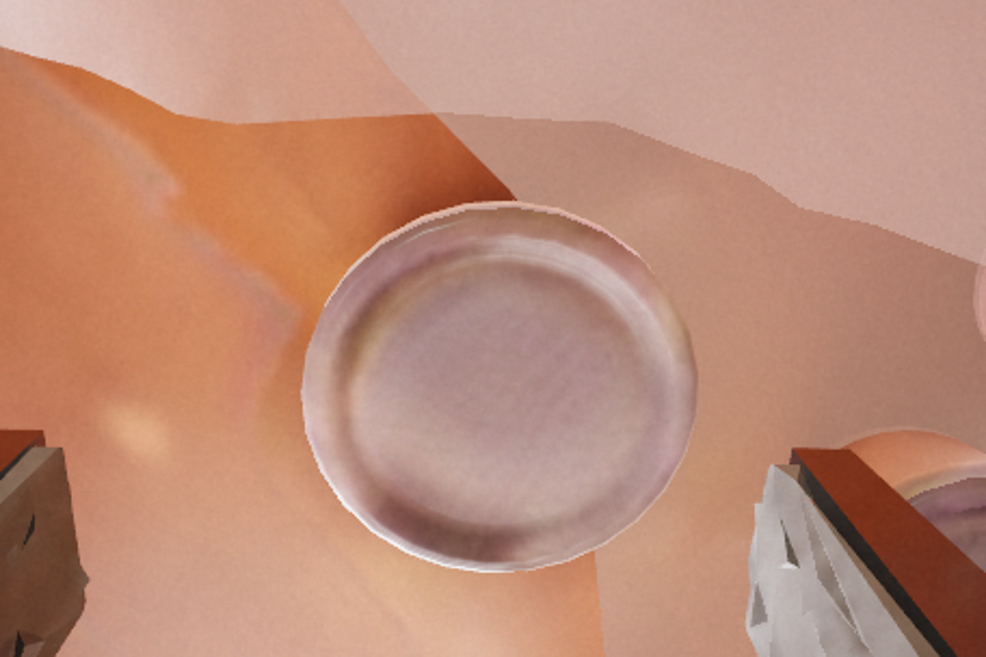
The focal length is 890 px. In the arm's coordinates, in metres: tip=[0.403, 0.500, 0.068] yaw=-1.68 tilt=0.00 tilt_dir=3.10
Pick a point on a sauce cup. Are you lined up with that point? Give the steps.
Sauce cup: pixel (427, 418)
Where the gripper would land: (424, 408)
Error right in the picture ≈ 0.000 m
Error up in the picture ≈ -0.002 m
Picture right, in the arm's axes = (cos(yaw), sin(yaw)) = (cos(-1.68), sin(-1.68)) = (-0.109, -0.994)
Picture up, in the arm's axes = (-sin(yaw), cos(yaw)) = (0.994, -0.109)
Move = error right × picture right + error up × picture up = 0.000 × (-0.109, -0.994) + (-0.002) × (0.994, -0.109) = (-0.002, 0.000) m
Goal = tip + move = (0.403, 0.500) + (-0.002, 0.000) = (0.401, 0.500) m
Length of the move = √((-0.002)² + 0.000²) = 0.002 m
Lined up (within 0.02 m)? 0.002 < 0.02, so yes
